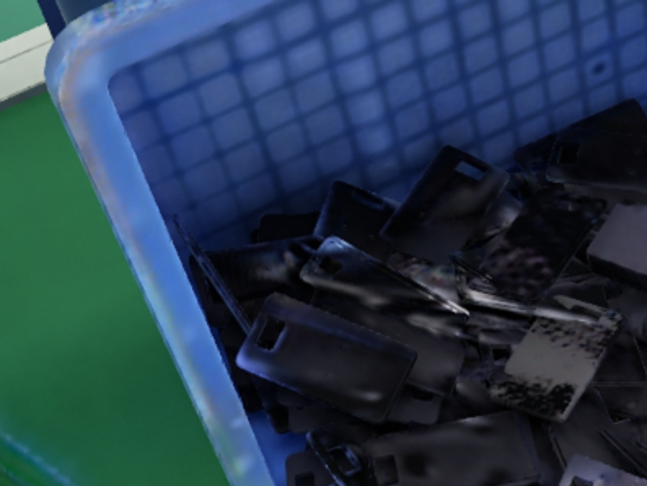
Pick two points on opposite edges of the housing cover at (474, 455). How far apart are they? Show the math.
Actual size: about 6.8 cm
Edges: (366, 477), (534, 444)
Size in pixels = sqrt((534 - 366)^2 + (477 - 444)^2) = 171 px
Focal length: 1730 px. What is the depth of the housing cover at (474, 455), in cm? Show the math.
Depth = focal length * actual size / size in pixels = 1730 * 6.8 / 171 = 68.8 cm
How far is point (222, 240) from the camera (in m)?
0.784
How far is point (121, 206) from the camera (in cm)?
49.9
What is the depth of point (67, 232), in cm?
88.7
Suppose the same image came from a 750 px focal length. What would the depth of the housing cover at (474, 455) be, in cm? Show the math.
Depth = focal length * actual size / size in pixels = 750 * 6.8 / 171 = 29.8 cm
